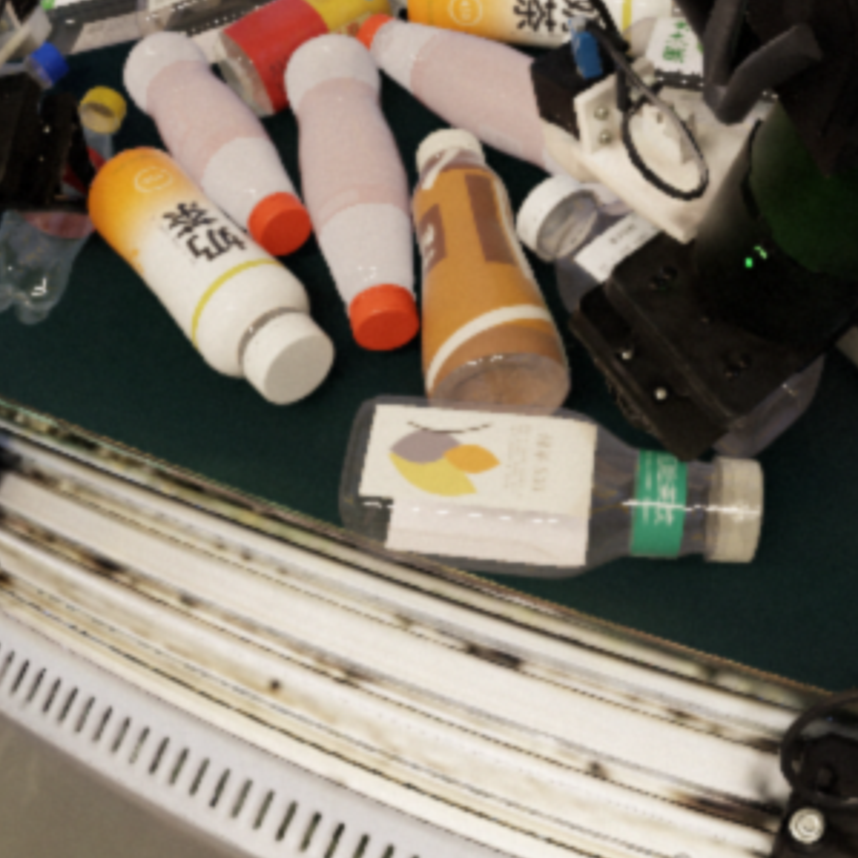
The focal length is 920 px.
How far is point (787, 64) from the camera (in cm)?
15.2
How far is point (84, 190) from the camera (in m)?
0.489
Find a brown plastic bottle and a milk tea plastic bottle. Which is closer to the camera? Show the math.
Brown plastic bottle: pixel (472, 311), depth ≈ 37.0 cm
Milk tea plastic bottle: pixel (216, 259), depth ≈ 41.4 cm
Compare the depths: 37.0 < 41.4
Answer: brown plastic bottle
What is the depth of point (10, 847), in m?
0.350
